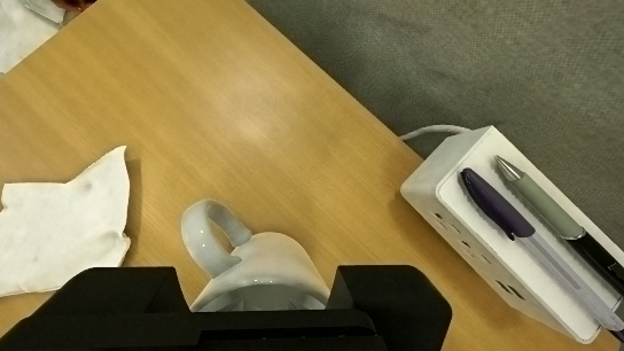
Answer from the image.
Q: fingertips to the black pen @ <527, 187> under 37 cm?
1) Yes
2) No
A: 1
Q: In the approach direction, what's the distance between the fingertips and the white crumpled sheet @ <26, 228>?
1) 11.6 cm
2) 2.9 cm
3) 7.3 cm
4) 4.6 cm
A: 3
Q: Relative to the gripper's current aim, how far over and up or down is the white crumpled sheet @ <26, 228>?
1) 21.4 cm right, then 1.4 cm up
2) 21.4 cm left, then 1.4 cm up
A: 2
